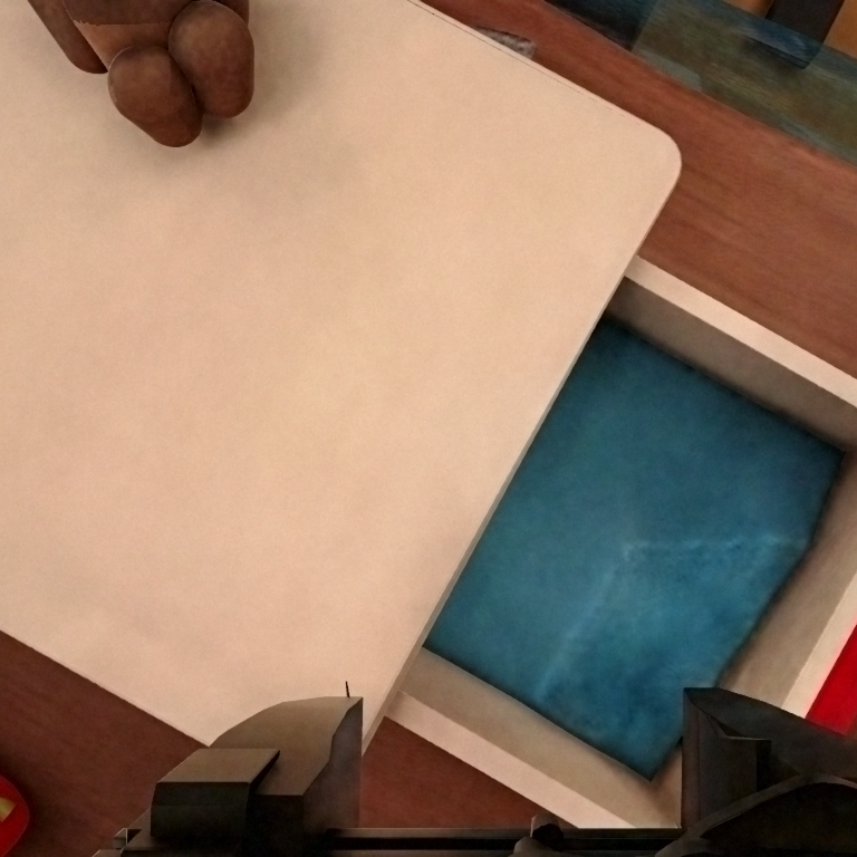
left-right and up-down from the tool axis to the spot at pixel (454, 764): left by 1.7 cm, then down by 4.1 cm
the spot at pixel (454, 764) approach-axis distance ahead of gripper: 13.0 cm
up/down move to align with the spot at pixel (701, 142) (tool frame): up by 15.7 cm
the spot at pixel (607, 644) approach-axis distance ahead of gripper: 8.7 cm
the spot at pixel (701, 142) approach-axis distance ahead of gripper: 12.4 cm
